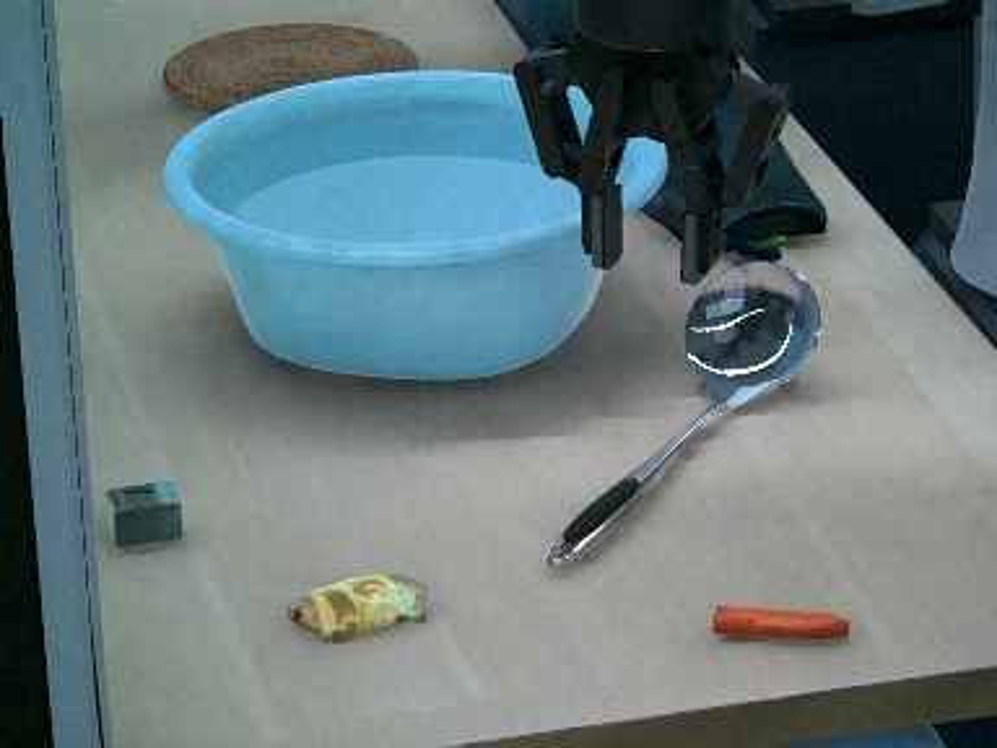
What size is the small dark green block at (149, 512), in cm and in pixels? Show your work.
Actual size ≈ 3.6 cm
Endpoints: (106, 519), (181, 508)
Apparent size = √((181 − 106)² + (519 − 508)²) = 76 px
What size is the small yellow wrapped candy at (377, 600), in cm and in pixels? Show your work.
Actual size ≈ 6.5 cm
Endpoints: (291, 618), (430, 590)
Apparent size = √((430 − 291)² + (618 − 590)²) = 142 px
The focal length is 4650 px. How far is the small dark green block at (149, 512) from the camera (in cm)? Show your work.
Distance from the camera = focal length × actual size ÷ apparent size = 4650 × 3.6 ÷ 76 = 220.3 cm
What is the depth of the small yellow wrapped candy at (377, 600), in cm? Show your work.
Distance from the camera = focal length × actual size ÷ apparent size = 4650 × 6.5 ÷ 142 = 212.9 cm
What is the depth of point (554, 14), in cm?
280.1
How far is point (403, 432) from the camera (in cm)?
230.5
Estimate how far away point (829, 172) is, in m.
2.615
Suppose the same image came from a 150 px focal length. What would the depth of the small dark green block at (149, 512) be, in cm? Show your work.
Distance from the camera = focal length × actual size ÷ apparent size = 150 × 3.6 ÷ 76 = 7.1 cm
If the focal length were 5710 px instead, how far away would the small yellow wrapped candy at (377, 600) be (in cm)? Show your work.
Distance from the camera = focal length × actual size ÷ apparent size = 5710 × 6.5 ÷ 142 = 261.4 cm
